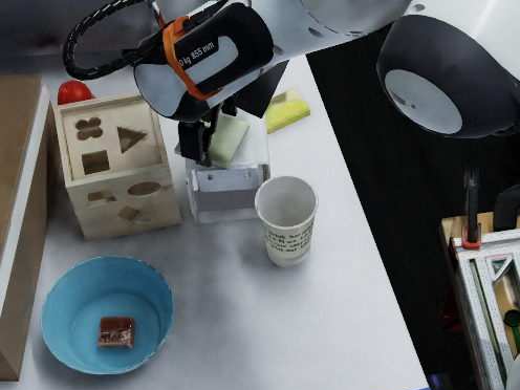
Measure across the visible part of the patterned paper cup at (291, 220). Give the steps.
Physical size ≈ 7.4 cm
Endpoints: (260, 220), (314, 220)
Size in pixels = 314 - 260 = 54 px
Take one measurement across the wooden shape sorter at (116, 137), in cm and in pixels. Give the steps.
Physical size ≈ 12.1 cm
Endpoints: (68, 147), (155, 130)
Size in pixels = sqrt((155 - 68)^2 + (147 - 130)^2) = 89 px
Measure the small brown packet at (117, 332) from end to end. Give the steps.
Physical size ≈ 4.9 cm
Endpoints: (98, 332), (135, 332)
Size in pixels = 135 - 98 = 37 px
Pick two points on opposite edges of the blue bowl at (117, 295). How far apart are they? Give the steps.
Physical size ≈ 17.4 cm
Endpoints: (41, 315), (173, 315)
Size in pixels = 173 - 41 = 132 px
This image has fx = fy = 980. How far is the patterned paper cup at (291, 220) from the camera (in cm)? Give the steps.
Depth = focal length * physical size / size in pixels = 980 * 7.4 / 54 = 134.3 cm
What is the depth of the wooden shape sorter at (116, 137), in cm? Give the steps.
Depth = focal length * physical size / size in pixels = 980 * 12.1 / 89 = 133.2 cm
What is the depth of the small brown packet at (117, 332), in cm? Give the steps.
Depth = focal length * physical size / size in pixels = 980 * 4.9 / 37 = 129.8 cm
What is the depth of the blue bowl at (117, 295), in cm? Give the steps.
Depth = focal length * physical size / size in pixels = 980 * 17.4 / 132 = 129.2 cm
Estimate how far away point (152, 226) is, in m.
1.44
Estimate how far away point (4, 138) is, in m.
1.33
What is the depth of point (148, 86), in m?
1.01
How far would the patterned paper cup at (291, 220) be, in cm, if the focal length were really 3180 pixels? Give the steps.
Depth = focal length * physical size / size in pixels = 3180 * 7.4 / 54 = 435.8 cm
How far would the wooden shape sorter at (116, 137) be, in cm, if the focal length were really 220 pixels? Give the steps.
Depth = focal length * physical size / size in pixels = 220 * 12.1 / 89 = 29.9 cm
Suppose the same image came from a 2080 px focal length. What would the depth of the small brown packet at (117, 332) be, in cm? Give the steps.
Depth = focal length * physical size / size in pixels = 2080 * 4.9 / 37 = 275.5 cm
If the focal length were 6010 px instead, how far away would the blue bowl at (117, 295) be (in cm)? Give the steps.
Depth = focal length * physical size / size in pixels = 6010 * 17.4 / 132 = 792.2 cm
